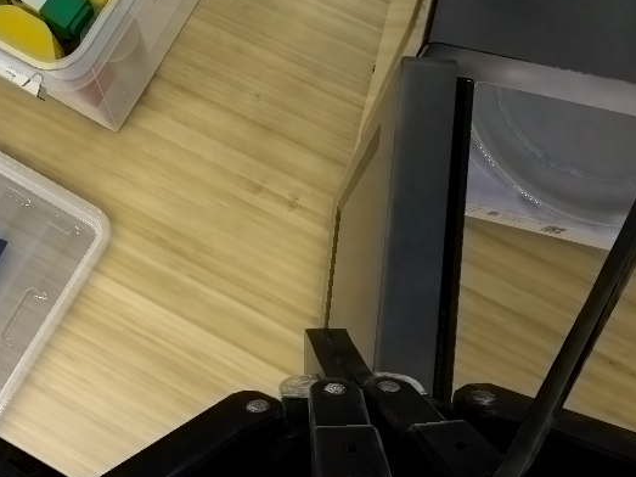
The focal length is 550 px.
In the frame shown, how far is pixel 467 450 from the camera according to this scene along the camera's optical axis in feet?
0.31

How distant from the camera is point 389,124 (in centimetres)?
25.7

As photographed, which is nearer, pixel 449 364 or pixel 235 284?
pixel 449 364

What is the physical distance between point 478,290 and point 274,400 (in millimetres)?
405

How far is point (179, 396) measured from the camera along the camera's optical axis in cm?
45.0

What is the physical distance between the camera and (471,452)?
0.10m

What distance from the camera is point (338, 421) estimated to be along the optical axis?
0.357 ft

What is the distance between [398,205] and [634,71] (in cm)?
11.3

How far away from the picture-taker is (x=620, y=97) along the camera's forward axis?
27.5 centimetres

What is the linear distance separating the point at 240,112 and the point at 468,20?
0.29m

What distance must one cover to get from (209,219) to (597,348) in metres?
0.34

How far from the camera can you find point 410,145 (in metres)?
0.24

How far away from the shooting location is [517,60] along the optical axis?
0.26 m

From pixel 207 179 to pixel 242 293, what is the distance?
0.11 m

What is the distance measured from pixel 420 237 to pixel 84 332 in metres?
0.34

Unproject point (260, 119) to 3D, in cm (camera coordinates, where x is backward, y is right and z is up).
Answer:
(-50.5, -5.5, 10.8)

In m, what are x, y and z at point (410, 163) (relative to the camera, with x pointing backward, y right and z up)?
(-0.240, 0.037, 0.031)

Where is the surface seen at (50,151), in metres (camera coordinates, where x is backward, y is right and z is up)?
(-0.478, -0.249, 0.081)

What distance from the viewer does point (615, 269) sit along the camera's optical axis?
3.13 inches
